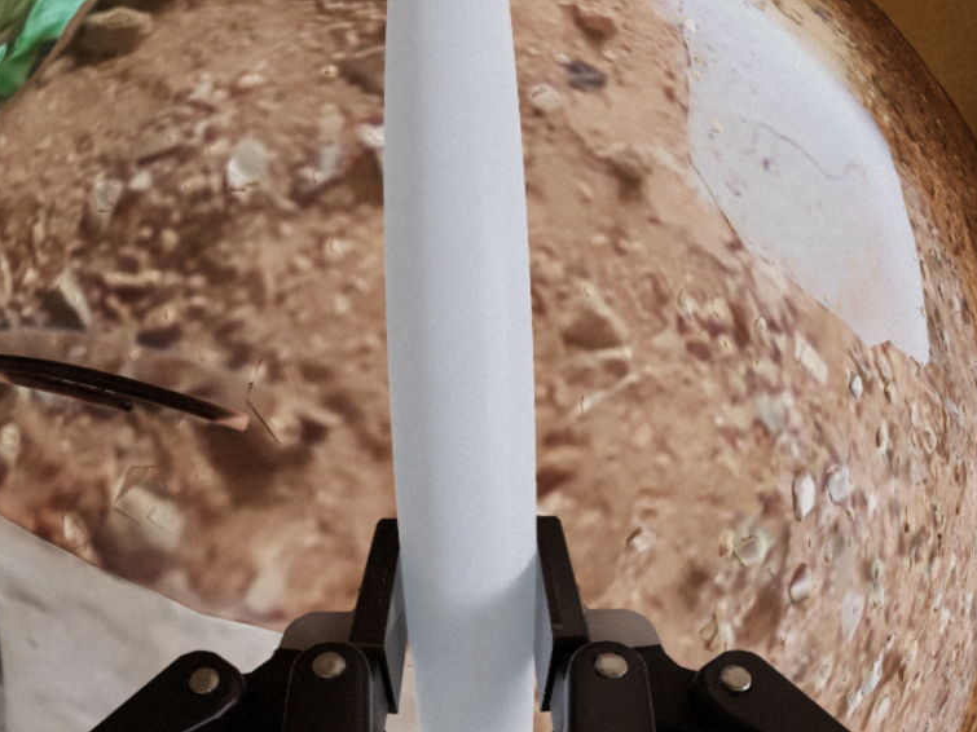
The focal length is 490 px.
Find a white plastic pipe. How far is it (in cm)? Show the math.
Pixel: (466, 726)
Edge pixels: (390, 411), (534, 406)
Span in pixels = sqrt((534 - 390)**2 + (411 - 406)**2) = 144 px
True span ~ 2.5 cm
Distance = focal length * true span / span in pixels = 490 * 2.5 / 144 = 8.5 cm
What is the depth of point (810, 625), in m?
0.350
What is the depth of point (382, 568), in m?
0.088
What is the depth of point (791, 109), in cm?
48.0
